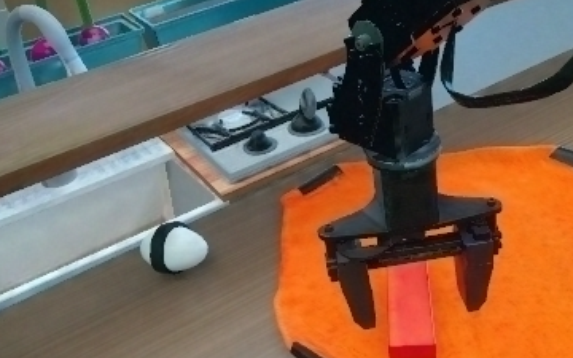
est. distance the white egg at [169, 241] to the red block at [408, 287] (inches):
7.1
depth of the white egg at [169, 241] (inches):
20.7
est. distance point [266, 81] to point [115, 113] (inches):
4.4
